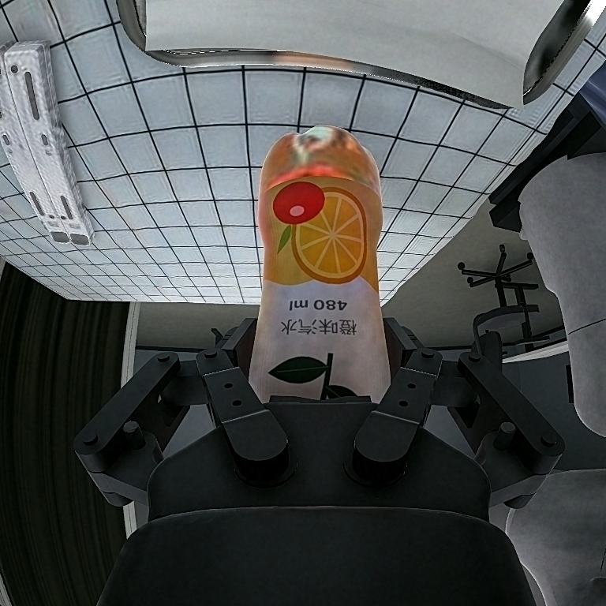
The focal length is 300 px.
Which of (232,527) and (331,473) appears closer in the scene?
(232,527)

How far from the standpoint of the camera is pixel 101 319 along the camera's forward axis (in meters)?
0.75

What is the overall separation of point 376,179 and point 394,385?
4.03 inches

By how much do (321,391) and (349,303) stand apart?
3.6cm

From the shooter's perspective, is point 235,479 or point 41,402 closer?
point 235,479

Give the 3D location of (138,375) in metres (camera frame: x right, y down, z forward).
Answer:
(-0.059, 0.026, 0.095)

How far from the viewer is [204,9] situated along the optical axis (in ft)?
0.31

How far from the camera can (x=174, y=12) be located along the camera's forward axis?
9.1cm

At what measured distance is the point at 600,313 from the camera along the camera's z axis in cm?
15.3

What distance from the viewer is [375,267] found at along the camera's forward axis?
13.4 cm

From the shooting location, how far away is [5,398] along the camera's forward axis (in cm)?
49.3

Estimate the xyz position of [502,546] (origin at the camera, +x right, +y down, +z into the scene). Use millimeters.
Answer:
(26, 32, 24)

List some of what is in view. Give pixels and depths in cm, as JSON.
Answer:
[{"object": "white folded laptop stand", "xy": [35, 96], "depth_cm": 10.9}]

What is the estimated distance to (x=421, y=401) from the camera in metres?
0.07

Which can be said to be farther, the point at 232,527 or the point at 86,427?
the point at 86,427

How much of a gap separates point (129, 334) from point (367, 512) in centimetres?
93.5

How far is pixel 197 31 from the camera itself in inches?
4.06

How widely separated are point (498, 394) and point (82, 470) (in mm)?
955
